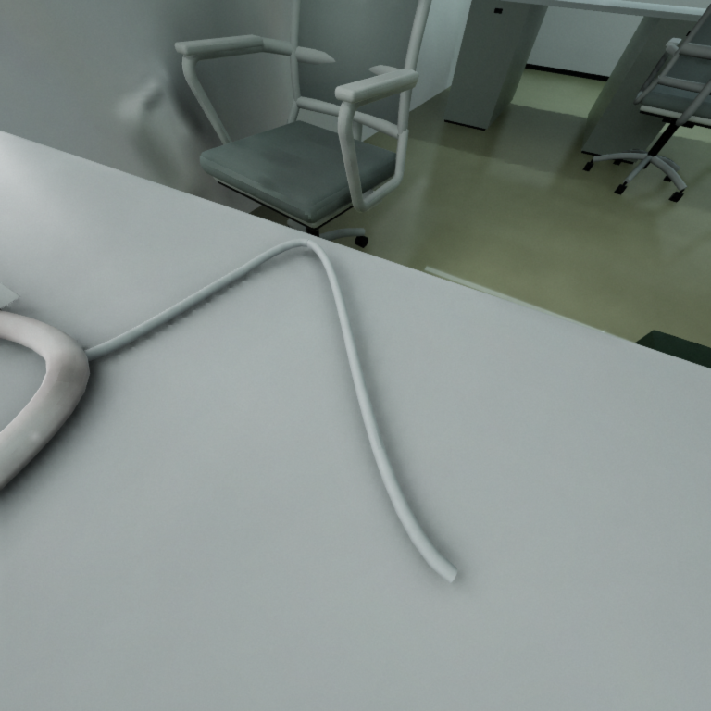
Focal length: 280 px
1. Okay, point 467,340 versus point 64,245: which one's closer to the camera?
Point 467,340
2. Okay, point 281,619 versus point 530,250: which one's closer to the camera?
Point 281,619
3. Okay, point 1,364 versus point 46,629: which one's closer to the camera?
Point 46,629
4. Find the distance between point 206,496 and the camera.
7.9 cm
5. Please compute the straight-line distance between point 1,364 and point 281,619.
12.8 cm
